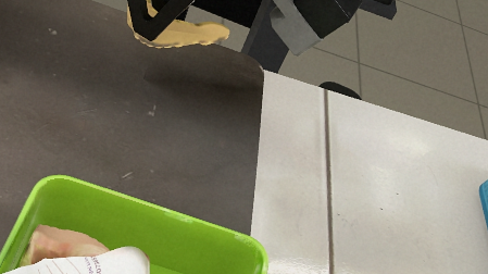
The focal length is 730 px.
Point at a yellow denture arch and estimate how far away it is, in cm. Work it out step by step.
Position in the image: (202, 36)
Opposite edges: (134, 36), (228, 29)
Span in the image = sqrt((228 - 134)^2 + (36 - 29)^2) = 94 px
Physical span: about 6.8 cm
Distance from the camera = focal length * physical span / span in the image = 730 * 6.8 / 94 = 52.8 cm
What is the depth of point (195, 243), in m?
0.44
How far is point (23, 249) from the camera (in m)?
0.43
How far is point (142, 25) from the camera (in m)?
0.47
